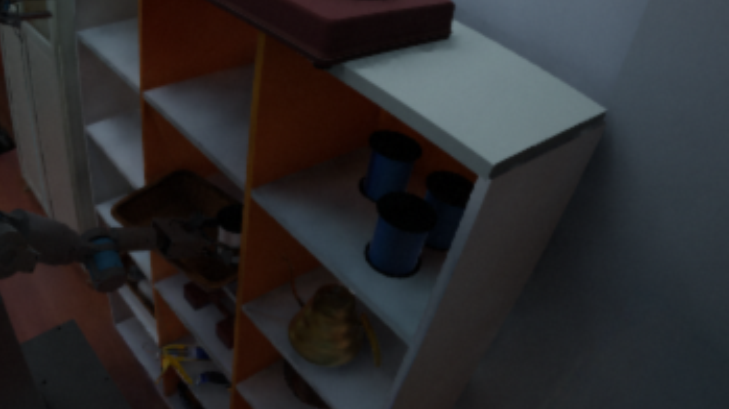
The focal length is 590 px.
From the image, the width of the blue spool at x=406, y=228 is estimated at 7.4cm.
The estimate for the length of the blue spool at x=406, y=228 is 12.9cm.
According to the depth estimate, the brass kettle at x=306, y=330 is 110.4cm from the camera.
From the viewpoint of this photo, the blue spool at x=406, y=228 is 81.5cm away.
